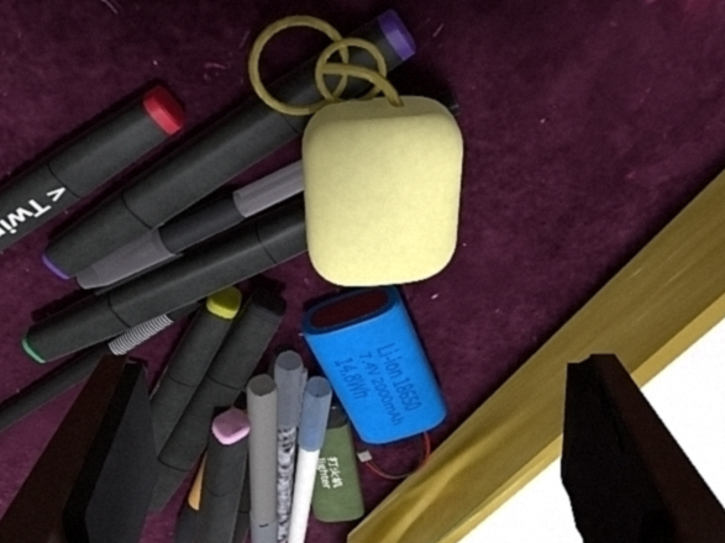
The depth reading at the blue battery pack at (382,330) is 11 inches.
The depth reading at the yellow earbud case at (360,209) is 9 inches.
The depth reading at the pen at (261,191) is 10 inches.
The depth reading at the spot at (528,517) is 15 inches.
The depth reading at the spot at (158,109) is 9 inches.
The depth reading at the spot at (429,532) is 13 inches.
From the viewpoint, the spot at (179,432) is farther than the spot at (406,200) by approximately 4 inches.
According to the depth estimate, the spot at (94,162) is 9 inches from the camera.
